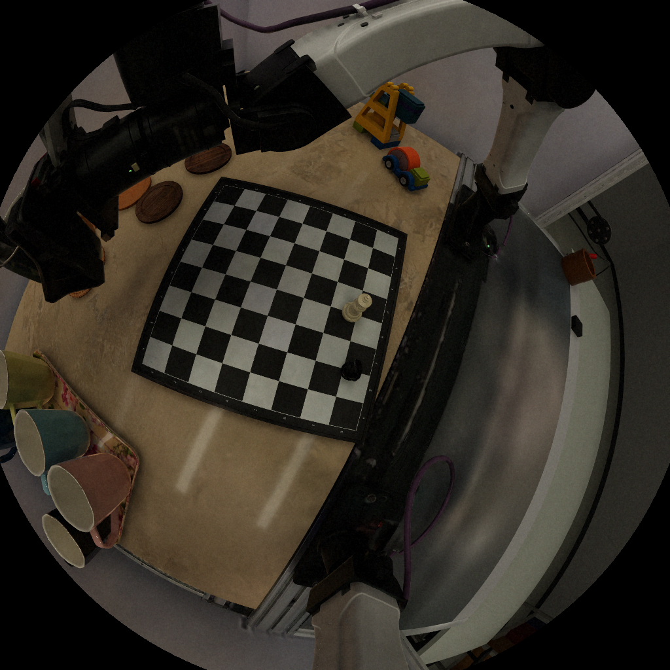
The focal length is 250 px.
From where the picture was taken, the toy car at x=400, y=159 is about 15 in away.
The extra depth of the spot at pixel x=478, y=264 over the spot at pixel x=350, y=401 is 4 in.
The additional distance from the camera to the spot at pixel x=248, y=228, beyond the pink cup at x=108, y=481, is 5 in.
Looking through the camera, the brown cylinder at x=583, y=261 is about 17 in away.
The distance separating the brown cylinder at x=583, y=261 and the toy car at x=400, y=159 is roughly 24 in.
